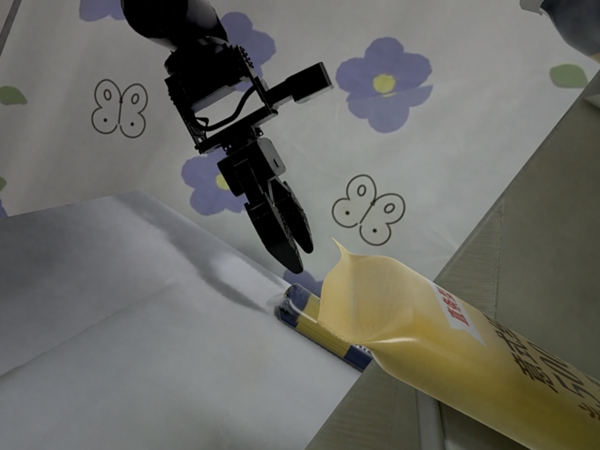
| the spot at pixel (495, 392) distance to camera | 157 mm |
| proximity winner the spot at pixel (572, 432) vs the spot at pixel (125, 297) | The spot at pixel (572, 432) |
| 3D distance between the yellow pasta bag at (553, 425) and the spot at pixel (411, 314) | 55 mm |
